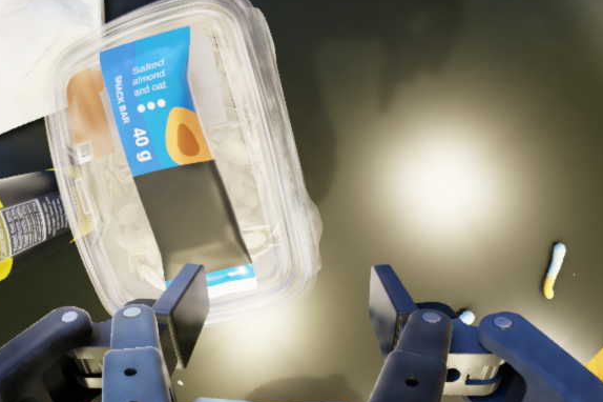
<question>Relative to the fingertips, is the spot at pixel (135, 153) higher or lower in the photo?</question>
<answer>higher</answer>
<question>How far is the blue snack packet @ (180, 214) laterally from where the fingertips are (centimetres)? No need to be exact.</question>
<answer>left 5</answer>
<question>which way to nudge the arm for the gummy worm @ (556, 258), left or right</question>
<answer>right</answer>
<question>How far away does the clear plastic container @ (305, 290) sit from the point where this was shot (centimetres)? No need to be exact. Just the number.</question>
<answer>18</answer>
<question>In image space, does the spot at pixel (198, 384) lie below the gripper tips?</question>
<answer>yes</answer>
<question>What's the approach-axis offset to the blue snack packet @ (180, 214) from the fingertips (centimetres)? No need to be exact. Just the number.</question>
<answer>3</answer>
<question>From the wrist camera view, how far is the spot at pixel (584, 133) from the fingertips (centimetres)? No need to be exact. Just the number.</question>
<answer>29</answer>
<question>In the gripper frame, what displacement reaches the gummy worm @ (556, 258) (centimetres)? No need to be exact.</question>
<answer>right 23, down 5, forward 10</answer>
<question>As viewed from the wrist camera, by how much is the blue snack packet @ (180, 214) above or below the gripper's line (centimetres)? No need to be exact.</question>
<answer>up 2</answer>
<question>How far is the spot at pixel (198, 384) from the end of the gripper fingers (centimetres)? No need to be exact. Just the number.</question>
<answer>22</answer>
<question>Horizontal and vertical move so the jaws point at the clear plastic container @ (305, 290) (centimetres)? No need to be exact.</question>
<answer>right 1, down 3</answer>
